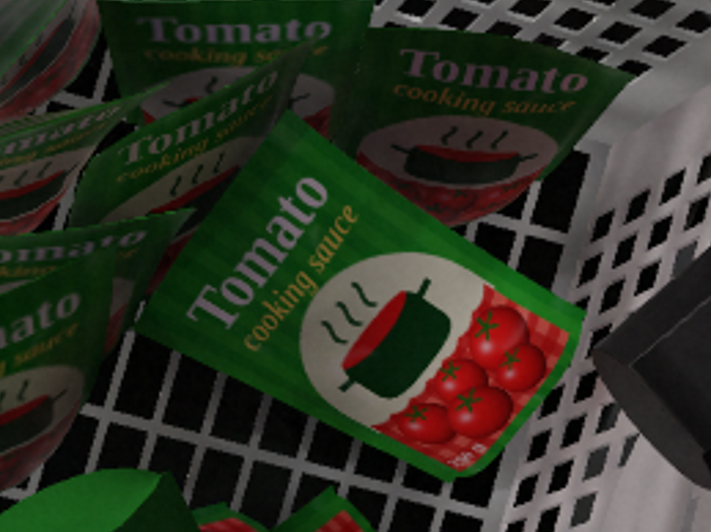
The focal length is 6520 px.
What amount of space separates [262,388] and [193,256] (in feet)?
0.226

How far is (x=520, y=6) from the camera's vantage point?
281.6 cm

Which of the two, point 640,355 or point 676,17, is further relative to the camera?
point 676,17

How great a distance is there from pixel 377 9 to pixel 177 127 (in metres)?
0.130

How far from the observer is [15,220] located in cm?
267.1

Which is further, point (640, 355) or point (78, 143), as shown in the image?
point (78, 143)

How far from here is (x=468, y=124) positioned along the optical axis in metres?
2.681

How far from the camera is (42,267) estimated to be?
102.11 inches

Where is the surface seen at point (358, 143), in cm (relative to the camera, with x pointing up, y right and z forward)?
(5.1, 0.1, 272.1)

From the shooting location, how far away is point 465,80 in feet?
8.716

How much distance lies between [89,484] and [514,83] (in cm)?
23.8

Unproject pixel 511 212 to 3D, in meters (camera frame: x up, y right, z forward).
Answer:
(0.023, 0.067, 2.796)

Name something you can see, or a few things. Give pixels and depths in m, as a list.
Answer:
- sauce pouch [360,349]: 2.700 m

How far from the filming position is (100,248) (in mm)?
2588

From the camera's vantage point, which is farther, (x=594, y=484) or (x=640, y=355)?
(x=594, y=484)

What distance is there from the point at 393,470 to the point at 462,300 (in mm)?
99

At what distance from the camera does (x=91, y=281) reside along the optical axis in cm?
258.9

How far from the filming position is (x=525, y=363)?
272.2 centimetres
